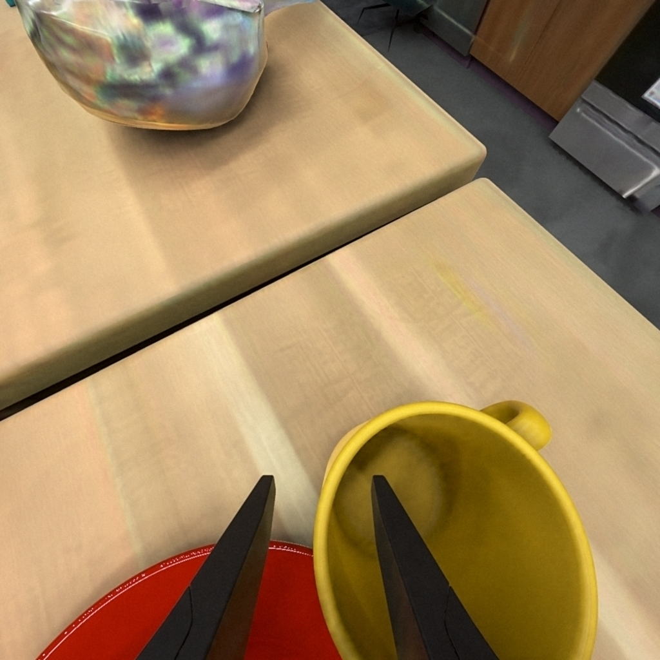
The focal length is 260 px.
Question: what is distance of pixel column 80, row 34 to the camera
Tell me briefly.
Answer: Roughly 6.7 inches.

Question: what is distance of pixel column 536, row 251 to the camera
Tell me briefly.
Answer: Roughly 9.7 inches.

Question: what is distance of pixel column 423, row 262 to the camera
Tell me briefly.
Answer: Roughly 9.4 inches.

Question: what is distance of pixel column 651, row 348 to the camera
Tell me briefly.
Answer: Roughly 8.4 inches.

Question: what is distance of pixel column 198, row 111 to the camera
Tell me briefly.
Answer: Roughly 9.7 inches.

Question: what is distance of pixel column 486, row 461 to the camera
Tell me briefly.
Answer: Roughly 4.7 inches.

